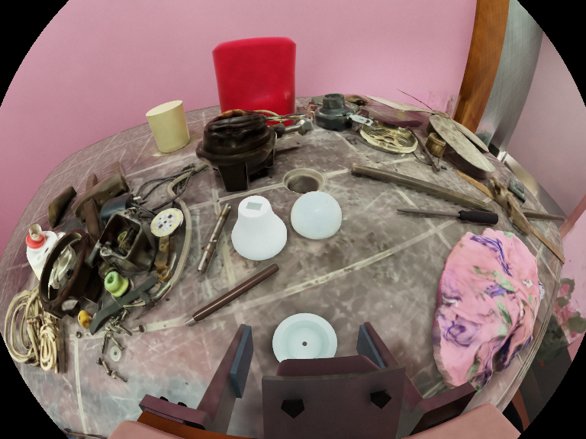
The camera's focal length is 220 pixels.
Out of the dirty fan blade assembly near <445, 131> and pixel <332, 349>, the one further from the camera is the dirty fan blade assembly near <445, 131>.
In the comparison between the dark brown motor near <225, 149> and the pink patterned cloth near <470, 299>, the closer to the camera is the pink patterned cloth.
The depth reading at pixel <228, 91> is 32.0 cm.
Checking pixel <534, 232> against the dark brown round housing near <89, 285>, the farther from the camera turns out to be pixel <534, 232>.
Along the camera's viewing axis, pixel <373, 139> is 35.9 cm out.
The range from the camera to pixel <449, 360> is 12.0 cm.
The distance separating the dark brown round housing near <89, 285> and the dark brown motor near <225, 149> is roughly 23.1 cm.
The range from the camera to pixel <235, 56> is 26.7 cm.
